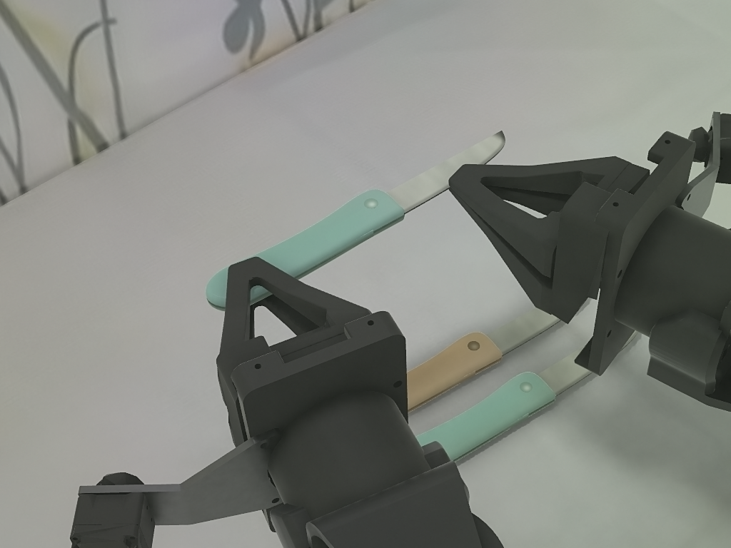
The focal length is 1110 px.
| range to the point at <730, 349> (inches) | 18.4 |
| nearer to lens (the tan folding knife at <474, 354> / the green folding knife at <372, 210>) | green folding knife |
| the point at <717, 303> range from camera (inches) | 17.8 |
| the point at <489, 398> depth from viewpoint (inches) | 23.0 |
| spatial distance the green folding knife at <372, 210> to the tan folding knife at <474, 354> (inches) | 4.9 |
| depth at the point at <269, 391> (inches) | 15.8 |
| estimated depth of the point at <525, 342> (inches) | 24.1 |
